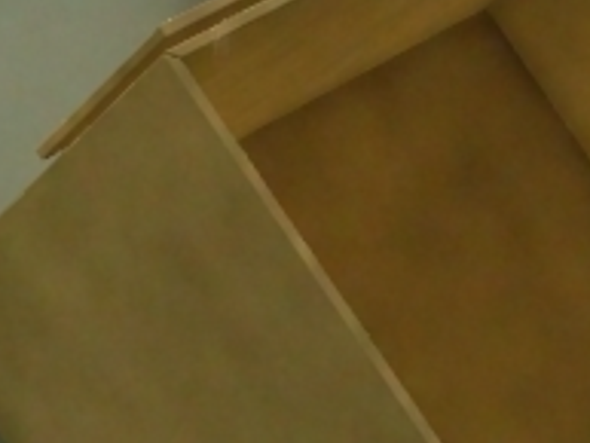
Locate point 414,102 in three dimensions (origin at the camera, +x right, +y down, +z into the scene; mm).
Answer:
(36, -36, 1959)

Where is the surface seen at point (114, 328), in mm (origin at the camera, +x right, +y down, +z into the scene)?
(-50, 29, 1781)

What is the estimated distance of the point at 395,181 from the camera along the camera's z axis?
1942 mm

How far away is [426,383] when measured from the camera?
191.4 centimetres

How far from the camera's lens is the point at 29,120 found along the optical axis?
6.208 ft

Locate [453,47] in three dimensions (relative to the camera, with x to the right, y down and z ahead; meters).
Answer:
(0.048, -0.053, 1.976)

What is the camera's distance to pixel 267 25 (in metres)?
1.76

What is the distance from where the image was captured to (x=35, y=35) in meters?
1.91

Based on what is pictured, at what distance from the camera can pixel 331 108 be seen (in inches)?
76.49

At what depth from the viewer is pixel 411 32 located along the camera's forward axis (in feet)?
6.36

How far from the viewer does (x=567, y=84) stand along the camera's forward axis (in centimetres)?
197.7

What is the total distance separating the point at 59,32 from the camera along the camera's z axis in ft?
6.27
